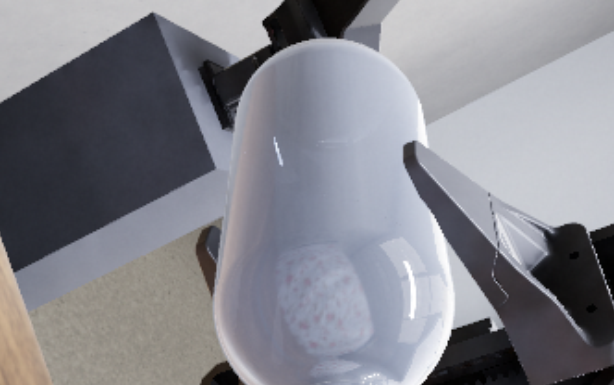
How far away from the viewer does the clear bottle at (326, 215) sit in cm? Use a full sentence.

From where the picture was taken, the clear bottle at (326, 215) is about 15.0 centimetres away.

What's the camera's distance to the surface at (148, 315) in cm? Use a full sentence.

Seen from the camera, the surface at (148, 315) lies at a depth of 182.3 centimetres.

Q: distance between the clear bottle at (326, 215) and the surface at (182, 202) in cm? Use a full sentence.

The estimated distance from the surface at (182, 202) to the clear bottle at (326, 215) is 45.4 centimetres.

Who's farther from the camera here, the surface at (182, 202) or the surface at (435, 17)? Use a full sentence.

Of the surface at (182, 202) and the surface at (435, 17), the one with the larger depth is the surface at (435, 17).

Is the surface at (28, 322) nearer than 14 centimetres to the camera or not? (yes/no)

No.

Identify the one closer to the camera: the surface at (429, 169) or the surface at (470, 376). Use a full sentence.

Depth-wise, of the surface at (429, 169) and the surface at (470, 376), the nearer is the surface at (429, 169).

